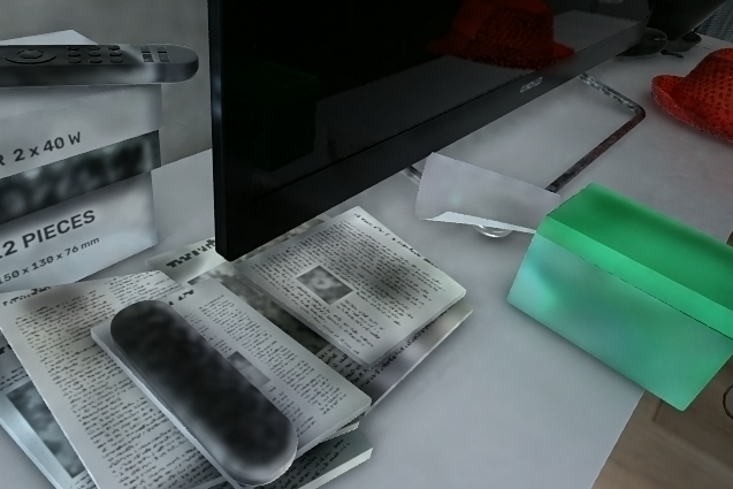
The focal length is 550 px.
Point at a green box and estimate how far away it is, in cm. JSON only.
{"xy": [679, 315], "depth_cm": 35.4}
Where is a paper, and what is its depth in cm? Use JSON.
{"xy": [443, 193], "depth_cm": 52.1}
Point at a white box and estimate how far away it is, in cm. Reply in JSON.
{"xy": [45, 176], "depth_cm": 34.1}
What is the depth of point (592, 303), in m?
0.394
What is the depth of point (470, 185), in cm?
53.8
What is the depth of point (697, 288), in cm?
34.8
